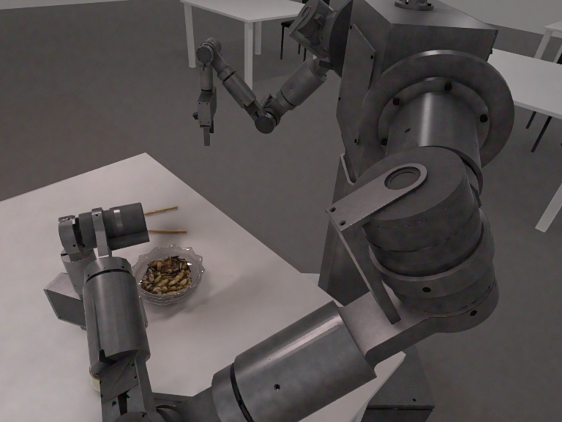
From the camera, how far is the clear bowl near (145, 259)?
a) 102.4 cm
b) 33.1 cm
c) 58.3 cm
d) 18.9 cm
Answer: a) 102.4 cm
How much distance separates the camera from the spot at pixel (339, 191)?
a) 206.6 cm
b) 96.7 cm
c) 441.3 cm
Answer: b) 96.7 cm
What is the distance between the camera and the spot at pixel (306, 29)?
a) 113.3 cm
b) 173.1 cm
c) 404.5 cm
d) 264.6 cm
Answer: a) 113.3 cm
What is the depth value of the spot at pixel (278, 116)?
a) 53.2 cm
b) 32.2 cm
c) 87.9 cm
d) 145.2 cm
Answer: d) 145.2 cm
Say which is nearer to the lens: the spot at pixel (336, 360) or the spot at pixel (358, 154).
a) the spot at pixel (336, 360)
b) the spot at pixel (358, 154)
Answer: a) the spot at pixel (336, 360)
From the camera's point of view, is the spot at pixel (328, 264) or the spot at pixel (139, 321) farther away?
a) the spot at pixel (139, 321)
b) the spot at pixel (328, 264)
Answer: b) the spot at pixel (328, 264)
How far is the clear bowl near (145, 259) from the spot at pixel (339, 191)?
a) 262.4 cm
b) 54.3 cm
c) 119.3 cm
Answer: b) 54.3 cm
